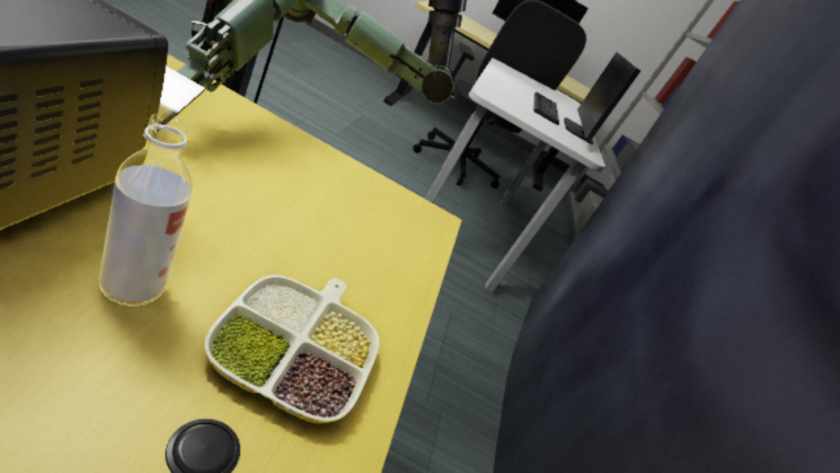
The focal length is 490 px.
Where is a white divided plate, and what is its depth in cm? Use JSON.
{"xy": [303, 343], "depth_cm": 52.0}
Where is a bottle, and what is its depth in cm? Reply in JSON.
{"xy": [139, 183], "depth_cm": 40.7}
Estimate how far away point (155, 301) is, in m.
0.499
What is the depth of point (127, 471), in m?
0.371
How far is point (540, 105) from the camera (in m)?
2.176
